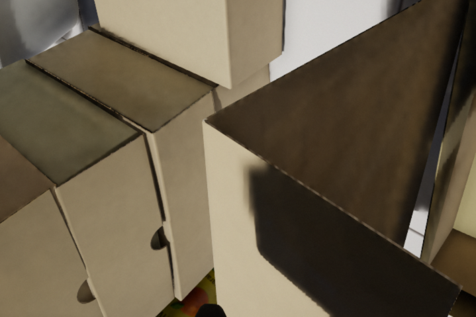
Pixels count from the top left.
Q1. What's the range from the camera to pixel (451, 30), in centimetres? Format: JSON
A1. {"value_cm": 22}

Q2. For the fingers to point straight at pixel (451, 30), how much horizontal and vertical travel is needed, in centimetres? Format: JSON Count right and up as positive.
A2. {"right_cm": 11, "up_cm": 5}

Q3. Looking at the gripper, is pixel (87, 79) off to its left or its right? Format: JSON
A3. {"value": "left"}

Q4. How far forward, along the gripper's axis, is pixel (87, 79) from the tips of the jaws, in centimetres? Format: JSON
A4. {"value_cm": 28}

